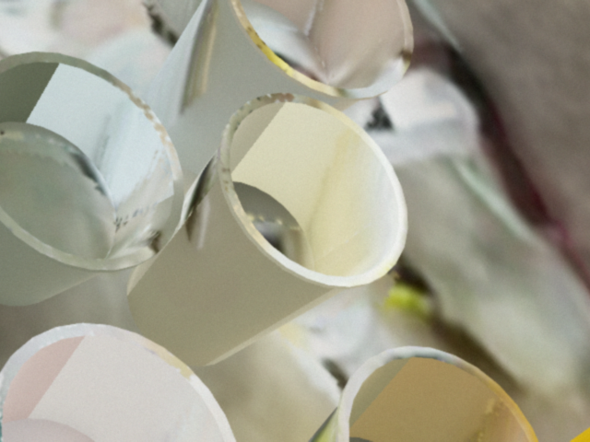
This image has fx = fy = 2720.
From the look of it, the grey-green cup @ (45,138) is 1.006 m from the camera.
The distance separating the grey-green cup @ (45,138) and the point at (122,164) is roughly 0.030 m.
Measured from the camera, the point at (157,275) is 1.004 m away.
In camera coordinates, the point at (300,144) has a depth of 1.007 m.
The depth of the point at (334,140) is 1.003 m.
